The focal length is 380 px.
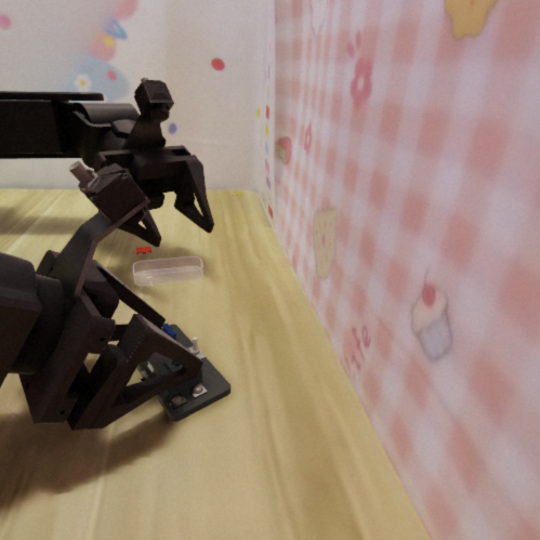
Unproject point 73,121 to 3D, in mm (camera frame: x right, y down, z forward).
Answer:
(-223, -167, 438)

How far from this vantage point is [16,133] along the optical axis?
0.471m

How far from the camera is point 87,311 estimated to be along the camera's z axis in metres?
0.212

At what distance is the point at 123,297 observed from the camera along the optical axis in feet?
0.997

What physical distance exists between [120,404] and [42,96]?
0.408m

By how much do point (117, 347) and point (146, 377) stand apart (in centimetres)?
7.9

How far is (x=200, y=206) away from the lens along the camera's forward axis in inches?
16.61

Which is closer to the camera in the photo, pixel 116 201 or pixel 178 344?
pixel 116 201

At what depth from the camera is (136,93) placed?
368 millimetres

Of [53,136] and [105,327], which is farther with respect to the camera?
[53,136]

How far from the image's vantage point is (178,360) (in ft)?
0.877

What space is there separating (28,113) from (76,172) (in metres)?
0.333

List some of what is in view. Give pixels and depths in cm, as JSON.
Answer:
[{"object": "clear plastic case", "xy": [169, 274], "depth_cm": 43.8}]

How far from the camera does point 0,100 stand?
1.499 ft

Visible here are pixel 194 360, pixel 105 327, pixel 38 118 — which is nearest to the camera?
pixel 105 327

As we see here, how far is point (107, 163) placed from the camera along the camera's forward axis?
394 millimetres

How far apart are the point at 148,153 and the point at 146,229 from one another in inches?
3.37

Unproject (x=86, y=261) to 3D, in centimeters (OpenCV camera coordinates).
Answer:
(-10.5, -0.5, 22.3)
